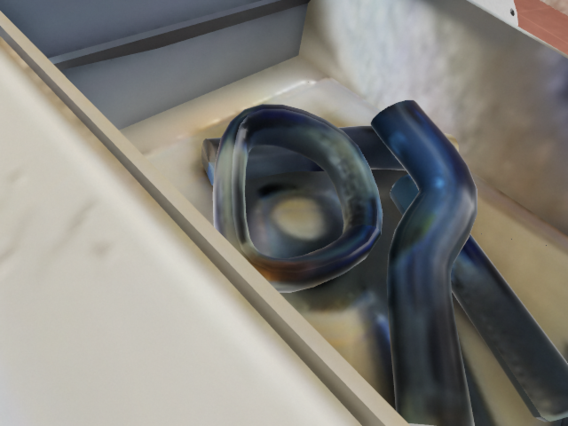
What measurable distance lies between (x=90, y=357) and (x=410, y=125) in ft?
0.38

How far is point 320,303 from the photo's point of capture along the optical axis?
0.12 m

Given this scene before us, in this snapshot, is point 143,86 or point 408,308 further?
point 143,86

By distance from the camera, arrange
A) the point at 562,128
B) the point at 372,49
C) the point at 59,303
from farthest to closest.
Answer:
the point at 372,49, the point at 562,128, the point at 59,303

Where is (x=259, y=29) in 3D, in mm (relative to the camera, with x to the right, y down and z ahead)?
(-12, -92, 179)

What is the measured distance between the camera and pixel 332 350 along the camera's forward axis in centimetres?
6.2

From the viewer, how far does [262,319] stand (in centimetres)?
6.9

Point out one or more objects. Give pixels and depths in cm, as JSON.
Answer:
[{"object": "dark straight bar", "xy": [491, 295], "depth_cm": 11.8}, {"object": "dark blue bent tube", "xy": [451, 192], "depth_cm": 11.8}, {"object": "dark glossy ring", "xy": [335, 259], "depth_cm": 10.8}]

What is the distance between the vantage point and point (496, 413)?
109 millimetres

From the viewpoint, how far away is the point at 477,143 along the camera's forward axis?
16.7 cm

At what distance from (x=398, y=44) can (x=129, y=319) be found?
166 millimetres

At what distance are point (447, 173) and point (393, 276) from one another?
0.131 feet

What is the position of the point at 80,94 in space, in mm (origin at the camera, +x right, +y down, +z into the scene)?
(-49, -28, 86)

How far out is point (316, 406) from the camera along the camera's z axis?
0.204 ft

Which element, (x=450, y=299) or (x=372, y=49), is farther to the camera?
(x=372, y=49)

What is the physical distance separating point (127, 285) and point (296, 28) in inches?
7.03

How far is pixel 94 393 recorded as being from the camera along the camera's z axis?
6.2cm

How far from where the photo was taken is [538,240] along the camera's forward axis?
6.12 inches
